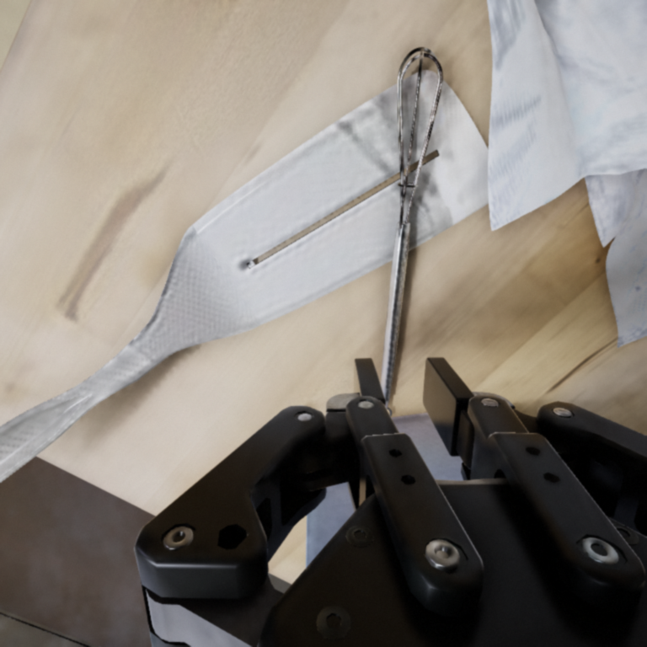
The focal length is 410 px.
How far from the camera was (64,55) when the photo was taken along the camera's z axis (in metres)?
0.160

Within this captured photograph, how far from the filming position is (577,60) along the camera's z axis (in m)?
0.144

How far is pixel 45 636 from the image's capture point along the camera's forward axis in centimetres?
34.6

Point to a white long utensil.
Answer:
[230, 304]

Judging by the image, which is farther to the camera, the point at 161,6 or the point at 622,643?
the point at 161,6

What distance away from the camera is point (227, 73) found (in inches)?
6.44

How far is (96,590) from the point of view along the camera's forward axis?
0.396 metres

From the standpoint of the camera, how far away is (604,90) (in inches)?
5.73

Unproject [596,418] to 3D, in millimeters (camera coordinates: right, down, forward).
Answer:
(75, 26, 112)

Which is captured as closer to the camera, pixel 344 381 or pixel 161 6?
pixel 161 6

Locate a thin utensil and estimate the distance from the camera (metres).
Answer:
(392, 330), 0.200 metres

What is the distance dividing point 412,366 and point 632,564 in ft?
0.517

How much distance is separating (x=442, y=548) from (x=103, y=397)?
0.542 feet

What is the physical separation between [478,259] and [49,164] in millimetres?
198

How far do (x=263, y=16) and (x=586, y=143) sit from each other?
5.33 inches

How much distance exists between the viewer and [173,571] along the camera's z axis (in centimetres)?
6.9

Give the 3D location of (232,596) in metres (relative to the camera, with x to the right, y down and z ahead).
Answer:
(-0.016, 0.047, 0.070)

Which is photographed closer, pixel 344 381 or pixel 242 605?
pixel 242 605

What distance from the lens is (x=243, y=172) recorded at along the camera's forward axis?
179mm
